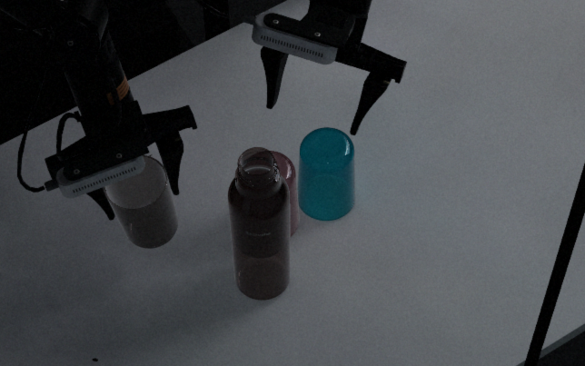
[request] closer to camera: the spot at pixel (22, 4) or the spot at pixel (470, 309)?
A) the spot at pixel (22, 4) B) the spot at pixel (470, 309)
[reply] A) the spot at pixel (22, 4)
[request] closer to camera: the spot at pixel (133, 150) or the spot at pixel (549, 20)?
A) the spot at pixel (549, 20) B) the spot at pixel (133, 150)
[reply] B) the spot at pixel (133, 150)
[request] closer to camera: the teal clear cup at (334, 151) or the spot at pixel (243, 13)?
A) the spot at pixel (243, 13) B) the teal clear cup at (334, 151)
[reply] B) the teal clear cup at (334, 151)
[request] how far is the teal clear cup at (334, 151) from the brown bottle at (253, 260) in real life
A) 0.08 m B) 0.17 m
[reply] B) 0.17 m
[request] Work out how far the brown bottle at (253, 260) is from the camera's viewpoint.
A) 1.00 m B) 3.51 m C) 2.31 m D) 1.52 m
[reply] D) 1.52 m
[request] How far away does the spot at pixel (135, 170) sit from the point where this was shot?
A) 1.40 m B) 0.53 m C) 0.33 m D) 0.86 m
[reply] A) 1.40 m
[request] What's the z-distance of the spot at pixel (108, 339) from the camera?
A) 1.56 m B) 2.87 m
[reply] A) 1.56 m
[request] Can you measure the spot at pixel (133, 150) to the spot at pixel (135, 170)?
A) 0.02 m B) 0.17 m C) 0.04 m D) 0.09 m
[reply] A) 0.02 m
